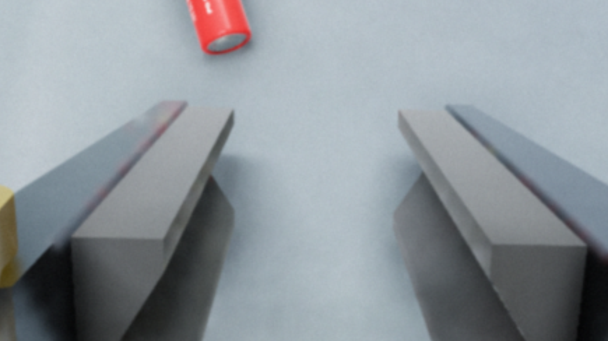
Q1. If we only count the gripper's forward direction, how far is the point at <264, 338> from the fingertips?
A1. 0.013 meters.

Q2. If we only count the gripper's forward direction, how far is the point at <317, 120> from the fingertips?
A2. 0.031 meters.

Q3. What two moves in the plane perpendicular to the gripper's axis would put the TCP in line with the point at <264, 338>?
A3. Left 0.009 meters and down 0.036 meters.

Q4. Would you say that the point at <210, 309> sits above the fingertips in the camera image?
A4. No.

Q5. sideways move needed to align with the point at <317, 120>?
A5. Right 0.001 meters.

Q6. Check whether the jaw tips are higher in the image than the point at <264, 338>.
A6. Yes.

